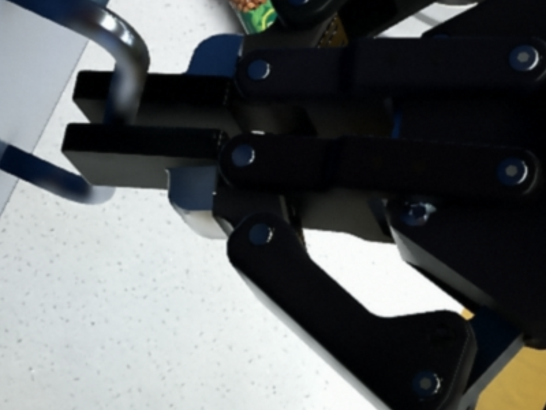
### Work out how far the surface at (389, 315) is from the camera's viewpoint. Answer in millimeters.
Close to 1067 mm.

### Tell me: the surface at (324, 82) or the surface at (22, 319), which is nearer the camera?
The surface at (324, 82) sits closer.

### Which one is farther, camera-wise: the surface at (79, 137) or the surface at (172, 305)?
The surface at (172, 305) is further.

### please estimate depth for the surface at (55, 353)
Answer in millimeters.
Looks like 1015 mm.

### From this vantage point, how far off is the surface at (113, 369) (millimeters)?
1019 mm from the camera.

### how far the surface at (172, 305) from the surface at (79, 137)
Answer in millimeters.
I'd say 703 mm.

